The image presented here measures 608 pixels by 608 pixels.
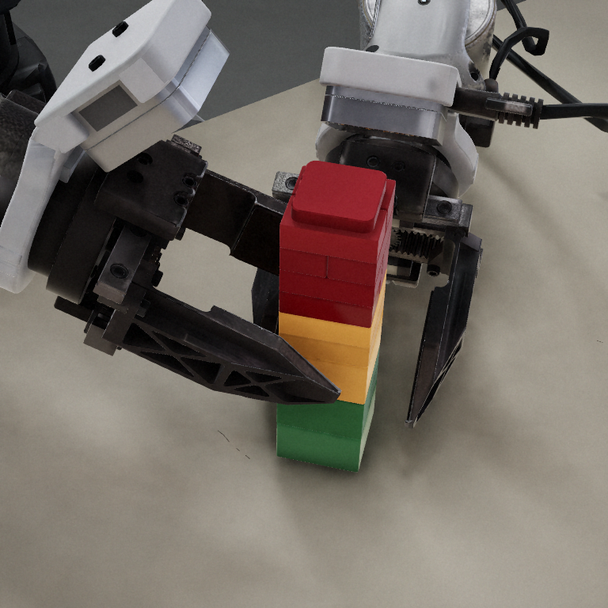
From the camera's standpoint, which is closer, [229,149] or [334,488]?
[334,488]

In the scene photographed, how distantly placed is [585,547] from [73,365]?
0.697ft

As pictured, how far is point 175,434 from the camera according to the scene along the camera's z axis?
1.531 feet

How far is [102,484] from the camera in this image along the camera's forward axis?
448 mm

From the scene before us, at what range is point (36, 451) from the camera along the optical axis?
0.459m

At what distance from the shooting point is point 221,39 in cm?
210.5

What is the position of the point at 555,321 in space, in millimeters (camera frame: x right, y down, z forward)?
(107, 7, 516)

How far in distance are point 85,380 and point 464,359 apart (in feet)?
0.508

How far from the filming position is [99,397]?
479mm

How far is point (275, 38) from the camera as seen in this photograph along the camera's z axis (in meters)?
2.111

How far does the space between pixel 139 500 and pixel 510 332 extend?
0.173 m

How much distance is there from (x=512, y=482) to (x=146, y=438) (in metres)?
0.140

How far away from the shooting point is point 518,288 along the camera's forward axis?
53.0 cm

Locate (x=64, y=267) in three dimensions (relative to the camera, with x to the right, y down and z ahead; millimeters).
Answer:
(-77, -12, 391)

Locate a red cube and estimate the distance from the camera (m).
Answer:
[354,254], 0.380 m

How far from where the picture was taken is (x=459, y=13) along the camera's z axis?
50.1cm

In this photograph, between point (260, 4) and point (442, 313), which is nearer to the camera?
point (442, 313)
